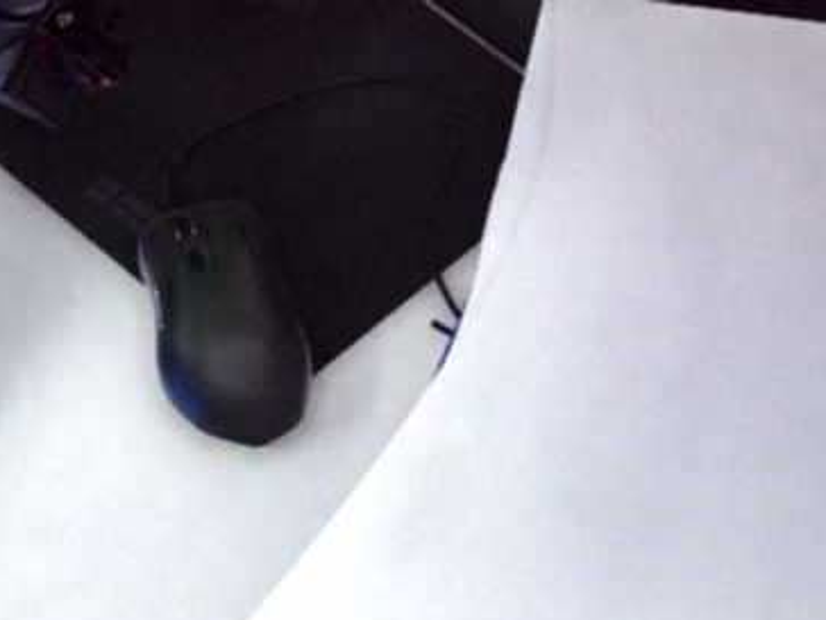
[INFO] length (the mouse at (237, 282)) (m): 0.1
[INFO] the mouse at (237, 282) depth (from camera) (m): 1.5
